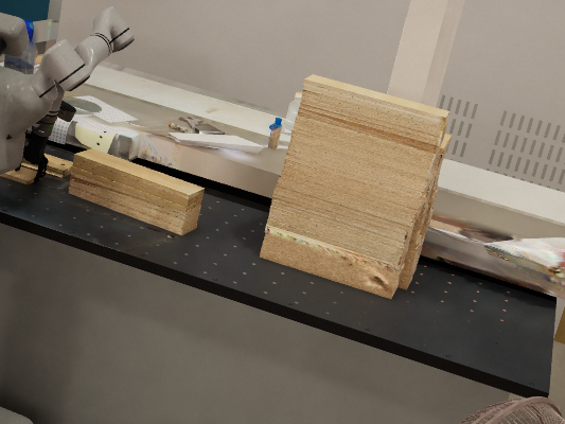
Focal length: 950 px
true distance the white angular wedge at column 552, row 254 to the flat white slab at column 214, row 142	3.7 feet
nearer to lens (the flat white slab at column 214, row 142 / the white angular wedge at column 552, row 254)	the white angular wedge
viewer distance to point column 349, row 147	8.0 feet
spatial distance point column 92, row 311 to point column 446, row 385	3.4 feet
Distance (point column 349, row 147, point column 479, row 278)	2.1 feet
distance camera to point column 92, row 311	9.0 feet
